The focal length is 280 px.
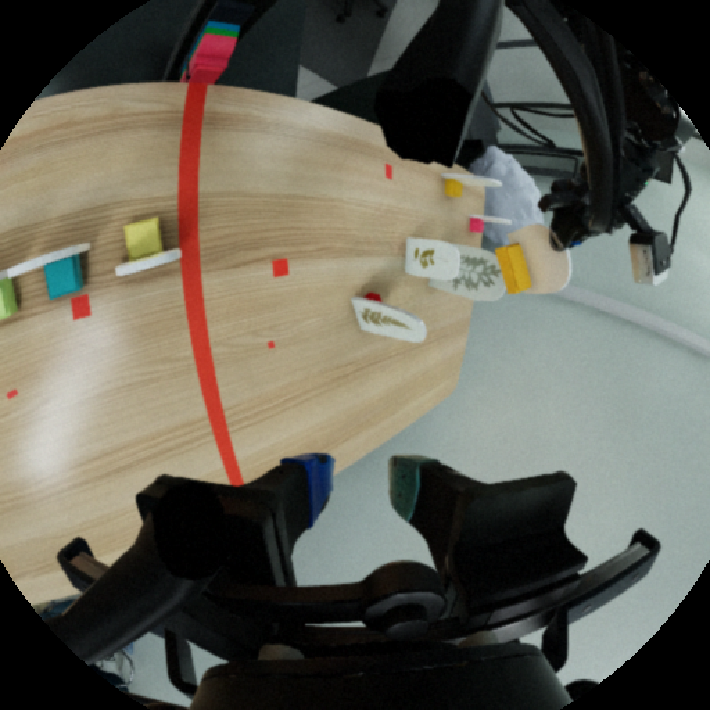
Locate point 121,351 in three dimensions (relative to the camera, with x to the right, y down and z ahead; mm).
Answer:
(-223, -3, 205)

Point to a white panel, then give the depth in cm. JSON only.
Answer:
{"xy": [524, 272], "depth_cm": 31.7}

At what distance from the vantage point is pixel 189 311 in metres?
0.245

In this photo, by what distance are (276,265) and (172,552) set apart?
31.5cm

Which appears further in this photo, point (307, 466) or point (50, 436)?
point (50, 436)

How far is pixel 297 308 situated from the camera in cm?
33.8

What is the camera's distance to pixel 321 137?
0.266m

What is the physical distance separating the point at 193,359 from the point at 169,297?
71 millimetres

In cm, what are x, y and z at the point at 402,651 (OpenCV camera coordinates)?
(0.7, 4.2, 2.4)

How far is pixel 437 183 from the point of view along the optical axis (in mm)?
441

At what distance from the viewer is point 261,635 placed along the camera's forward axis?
2.5 cm

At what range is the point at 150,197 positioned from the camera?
6.98 inches

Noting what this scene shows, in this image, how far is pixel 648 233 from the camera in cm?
12.2

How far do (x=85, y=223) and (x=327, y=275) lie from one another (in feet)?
0.940

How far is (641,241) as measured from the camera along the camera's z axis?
5.02 inches

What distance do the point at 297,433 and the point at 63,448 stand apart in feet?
1.068

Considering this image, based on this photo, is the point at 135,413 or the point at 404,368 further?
the point at 404,368

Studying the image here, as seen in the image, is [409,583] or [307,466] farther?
[307,466]
